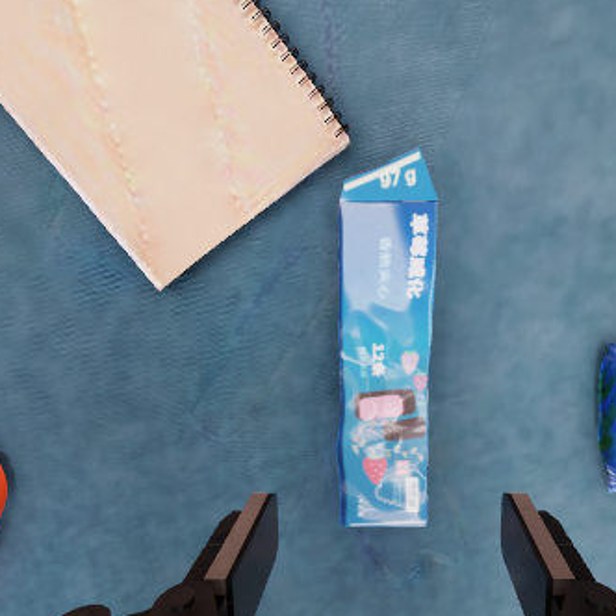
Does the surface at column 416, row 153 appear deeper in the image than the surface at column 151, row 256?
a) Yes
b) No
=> b)
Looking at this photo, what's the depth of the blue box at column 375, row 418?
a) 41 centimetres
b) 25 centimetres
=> b)
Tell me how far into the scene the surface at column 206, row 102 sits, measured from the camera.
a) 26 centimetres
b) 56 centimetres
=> a)
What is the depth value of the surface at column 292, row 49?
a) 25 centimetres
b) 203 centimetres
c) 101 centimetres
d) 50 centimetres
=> a)
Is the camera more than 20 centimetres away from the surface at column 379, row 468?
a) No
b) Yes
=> b)
